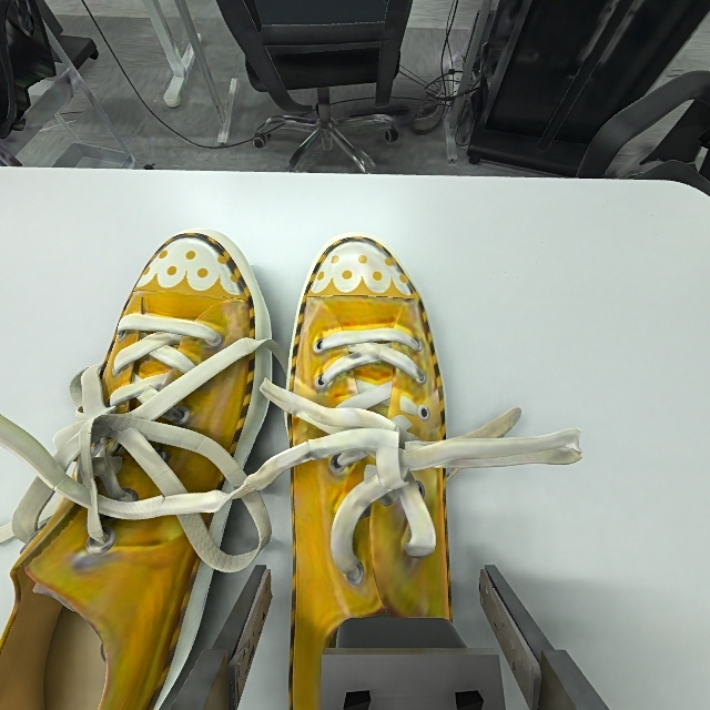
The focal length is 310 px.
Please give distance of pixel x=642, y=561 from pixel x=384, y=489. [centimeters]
16.3 cm or so.
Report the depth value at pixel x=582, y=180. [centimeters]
26.2 cm from the camera.
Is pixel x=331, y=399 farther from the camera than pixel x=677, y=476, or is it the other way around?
It would be pixel x=677, y=476.
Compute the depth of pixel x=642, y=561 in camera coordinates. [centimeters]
Estimated at 16.2 cm.
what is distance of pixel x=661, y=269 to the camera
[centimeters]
That's 22.9 cm.
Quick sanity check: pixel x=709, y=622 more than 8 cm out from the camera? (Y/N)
Y
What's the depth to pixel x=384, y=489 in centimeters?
Estimated at 10.4 cm.
